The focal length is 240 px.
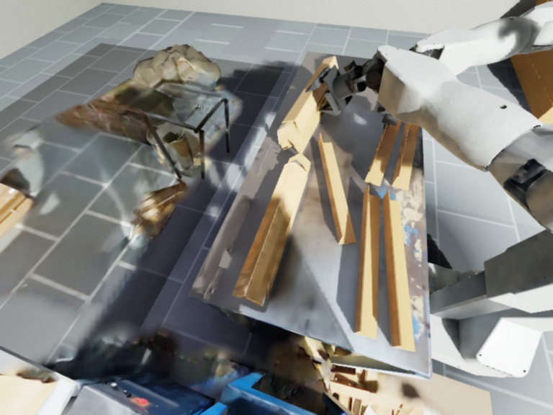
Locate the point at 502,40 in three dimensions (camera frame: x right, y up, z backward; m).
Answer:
(0.594, 0.438, -0.619)

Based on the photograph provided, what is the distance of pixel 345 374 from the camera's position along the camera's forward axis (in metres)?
1.311

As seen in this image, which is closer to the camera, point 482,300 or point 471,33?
point 471,33

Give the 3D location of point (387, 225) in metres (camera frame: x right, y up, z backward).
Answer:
(0.290, -0.048, -0.614)

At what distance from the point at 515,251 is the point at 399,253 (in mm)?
618

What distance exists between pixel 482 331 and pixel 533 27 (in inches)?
48.75

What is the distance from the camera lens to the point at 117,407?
29.29 inches

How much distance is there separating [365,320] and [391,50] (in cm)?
58.9

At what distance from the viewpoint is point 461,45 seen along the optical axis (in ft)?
1.939

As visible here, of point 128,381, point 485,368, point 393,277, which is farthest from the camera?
point 485,368

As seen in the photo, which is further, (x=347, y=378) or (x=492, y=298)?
(x=347, y=378)

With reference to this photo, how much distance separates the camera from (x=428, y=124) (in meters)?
0.447

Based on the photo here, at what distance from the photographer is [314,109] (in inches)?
29.04

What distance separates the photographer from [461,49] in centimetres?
59.9

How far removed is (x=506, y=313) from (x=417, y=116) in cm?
120.6

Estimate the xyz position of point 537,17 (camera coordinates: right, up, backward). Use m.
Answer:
(0.701, 0.510, -0.632)

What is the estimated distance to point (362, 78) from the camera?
0.550 m

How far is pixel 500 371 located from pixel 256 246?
1.419 m

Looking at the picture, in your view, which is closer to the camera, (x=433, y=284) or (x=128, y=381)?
(x=128, y=381)

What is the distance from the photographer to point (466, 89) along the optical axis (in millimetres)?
404

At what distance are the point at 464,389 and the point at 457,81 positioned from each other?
1.714 m

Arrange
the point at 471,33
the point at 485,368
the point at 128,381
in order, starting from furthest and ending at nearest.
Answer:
1. the point at 485,368
2. the point at 128,381
3. the point at 471,33

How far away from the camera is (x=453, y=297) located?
1.156 metres
